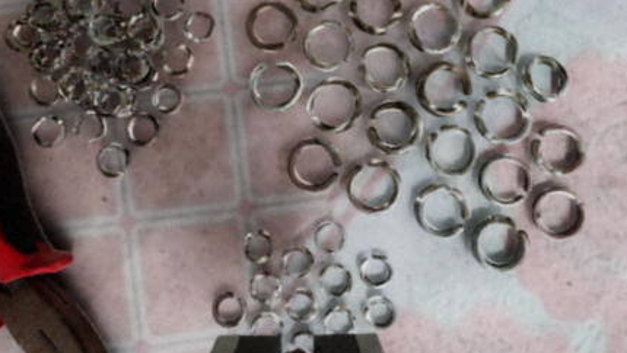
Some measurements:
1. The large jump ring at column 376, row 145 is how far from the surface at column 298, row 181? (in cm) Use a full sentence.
Going straight from the surface at column 298, row 181 to the large jump ring at column 376, row 145 covers 2.5cm.
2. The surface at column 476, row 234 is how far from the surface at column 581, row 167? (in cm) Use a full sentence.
Going straight from the surface at column 581, row 167 to the surface at column 476, row 234 covers 3.6cm.
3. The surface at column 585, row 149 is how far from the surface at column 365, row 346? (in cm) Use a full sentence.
Going straight from the surface at column 365, row 346 to the surface at column 585, row 149 covers 8.4cm.
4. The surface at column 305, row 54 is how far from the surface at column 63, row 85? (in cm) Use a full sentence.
Going straight from the surface at column 63, row 85 to the surface at column 305, row 54 covers 7.1cm.
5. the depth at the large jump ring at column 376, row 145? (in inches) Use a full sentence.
The large jump ring at column 376, row 145 appears at a camera distance of 3.8in.
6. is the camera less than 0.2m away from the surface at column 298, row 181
Yes
